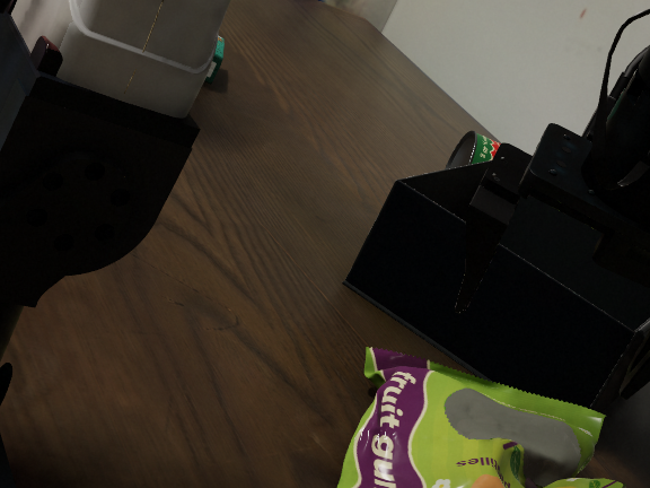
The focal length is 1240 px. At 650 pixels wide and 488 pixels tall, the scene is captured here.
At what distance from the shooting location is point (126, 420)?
557mm

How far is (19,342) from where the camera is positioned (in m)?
0.57

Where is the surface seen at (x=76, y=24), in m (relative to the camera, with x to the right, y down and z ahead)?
(-0.076, -0.067, 0.380)

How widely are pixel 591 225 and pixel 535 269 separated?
0.19 m

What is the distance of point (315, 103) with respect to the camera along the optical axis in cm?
118.1

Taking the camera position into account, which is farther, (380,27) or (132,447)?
(380,27)

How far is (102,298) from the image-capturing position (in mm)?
647

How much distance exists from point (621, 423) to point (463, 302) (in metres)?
0.25

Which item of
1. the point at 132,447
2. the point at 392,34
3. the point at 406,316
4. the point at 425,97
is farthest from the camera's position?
the point at 392,34

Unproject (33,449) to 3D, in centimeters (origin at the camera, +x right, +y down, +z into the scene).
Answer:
(-11.9, 8.3, 50.8)

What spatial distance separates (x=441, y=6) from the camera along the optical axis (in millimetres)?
1618

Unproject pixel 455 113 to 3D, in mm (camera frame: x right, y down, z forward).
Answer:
(150, -150, 1423)

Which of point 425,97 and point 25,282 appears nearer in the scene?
point 25,282

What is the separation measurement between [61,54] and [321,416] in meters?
0.31

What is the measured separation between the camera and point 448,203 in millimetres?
913

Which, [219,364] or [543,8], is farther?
[543,8]

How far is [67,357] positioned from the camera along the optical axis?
58.2 cm

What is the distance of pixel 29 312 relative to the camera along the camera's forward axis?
0.60 meters

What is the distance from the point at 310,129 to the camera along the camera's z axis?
1.10 metres

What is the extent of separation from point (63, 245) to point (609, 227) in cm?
26.3

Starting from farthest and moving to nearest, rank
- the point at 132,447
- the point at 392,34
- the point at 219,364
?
the point at 392,34 > the point at 219,364 > the point at 132,447

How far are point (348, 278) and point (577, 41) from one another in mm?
680
